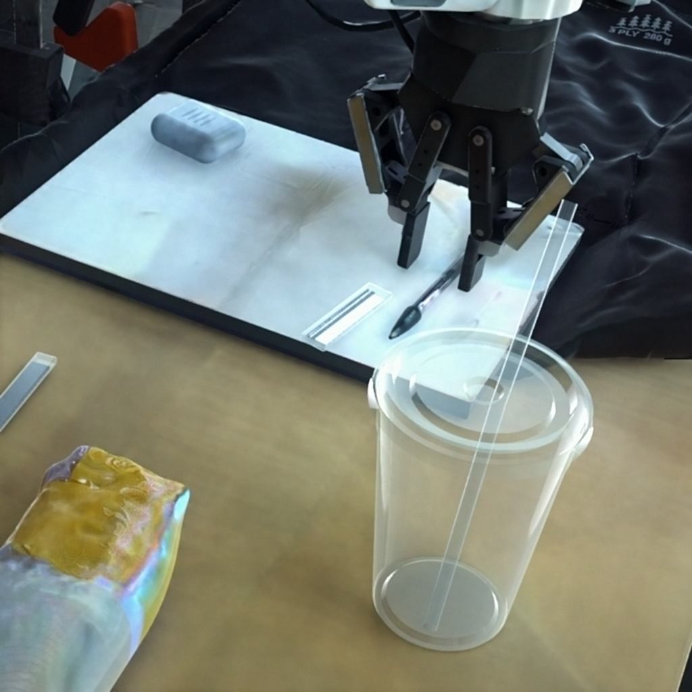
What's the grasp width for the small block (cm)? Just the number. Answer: 5.3
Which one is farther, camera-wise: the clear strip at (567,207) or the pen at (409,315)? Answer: pen
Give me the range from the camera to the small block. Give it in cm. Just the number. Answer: 101.0
